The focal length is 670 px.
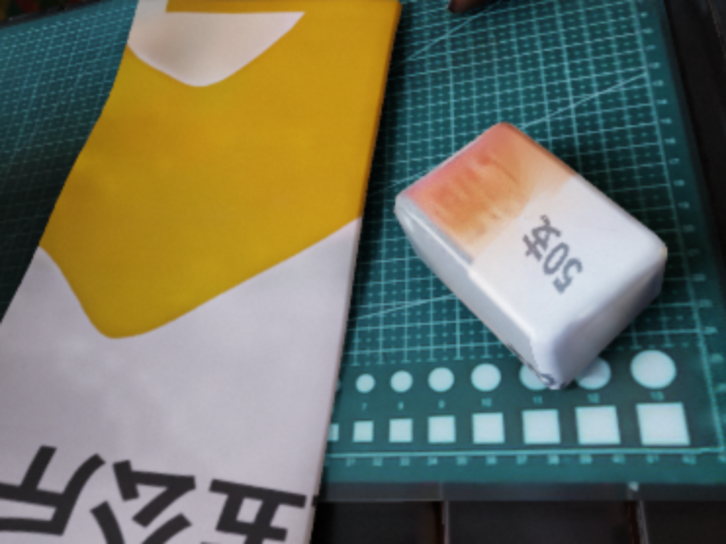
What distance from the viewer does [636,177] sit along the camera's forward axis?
0.829ft

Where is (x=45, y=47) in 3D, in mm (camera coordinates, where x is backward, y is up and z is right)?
(-404, 135, -191)

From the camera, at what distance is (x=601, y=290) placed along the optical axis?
0.672ft

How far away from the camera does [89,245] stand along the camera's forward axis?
0.279m

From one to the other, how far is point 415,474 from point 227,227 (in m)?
0.125

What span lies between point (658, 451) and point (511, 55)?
0.582ft

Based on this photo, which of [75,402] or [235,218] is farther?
[235,218]

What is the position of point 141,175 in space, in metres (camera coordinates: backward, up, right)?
(-0.296, 0.043, -0.098)

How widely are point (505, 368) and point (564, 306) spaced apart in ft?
0.122

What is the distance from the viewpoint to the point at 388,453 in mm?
228

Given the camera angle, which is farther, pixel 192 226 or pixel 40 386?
pixel 192 226

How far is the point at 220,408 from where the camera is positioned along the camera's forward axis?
0.788ft

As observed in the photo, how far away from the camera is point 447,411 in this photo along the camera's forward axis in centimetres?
23.0

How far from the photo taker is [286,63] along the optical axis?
317 millimetres

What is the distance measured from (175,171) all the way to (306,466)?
14.4cm

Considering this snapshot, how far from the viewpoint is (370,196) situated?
28.3 cm

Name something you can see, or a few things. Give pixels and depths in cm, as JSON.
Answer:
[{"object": "white orange box", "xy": [548, 233], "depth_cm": 21.8}]

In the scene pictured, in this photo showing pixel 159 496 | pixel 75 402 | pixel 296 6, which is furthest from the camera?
pixel 296 6
